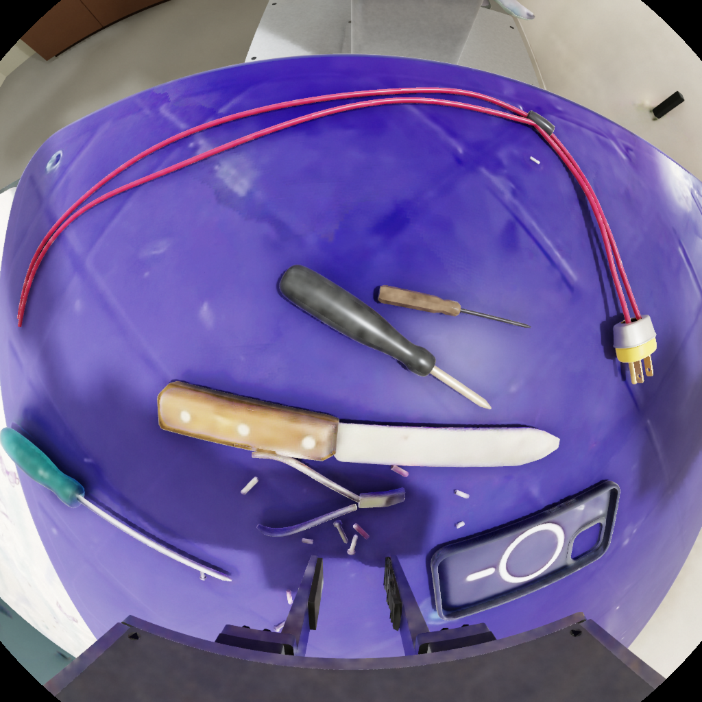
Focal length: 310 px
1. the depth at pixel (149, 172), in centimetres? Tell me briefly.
15.2 cm from the camera.
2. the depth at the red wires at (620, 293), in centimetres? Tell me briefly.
14.3 cm from the camera.
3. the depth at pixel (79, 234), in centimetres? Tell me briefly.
15.4 cm from the camera.
